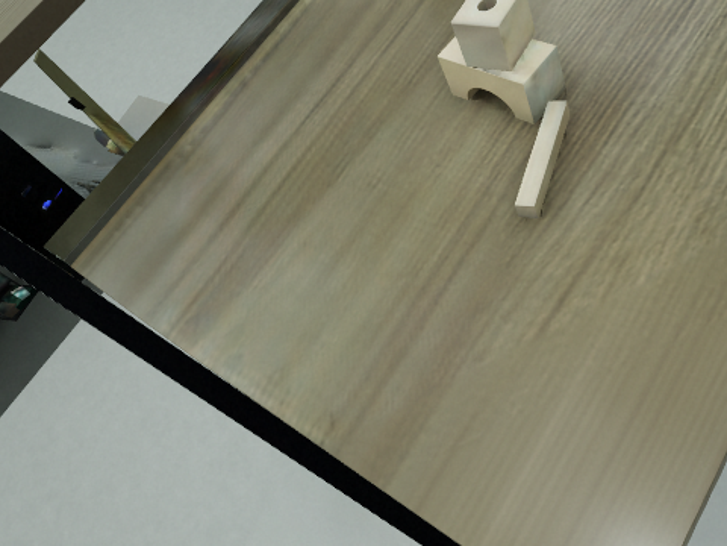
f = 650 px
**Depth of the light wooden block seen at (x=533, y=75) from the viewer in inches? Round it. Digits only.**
13

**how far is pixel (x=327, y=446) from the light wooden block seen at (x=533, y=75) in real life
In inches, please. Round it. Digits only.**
8

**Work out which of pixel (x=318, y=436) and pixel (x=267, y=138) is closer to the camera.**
pixel (x=318, y=436)

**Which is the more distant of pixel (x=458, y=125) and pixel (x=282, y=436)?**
pixel (x=282, y=436)

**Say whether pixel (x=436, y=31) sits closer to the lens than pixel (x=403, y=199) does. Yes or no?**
No.

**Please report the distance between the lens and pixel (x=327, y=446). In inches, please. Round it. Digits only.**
12

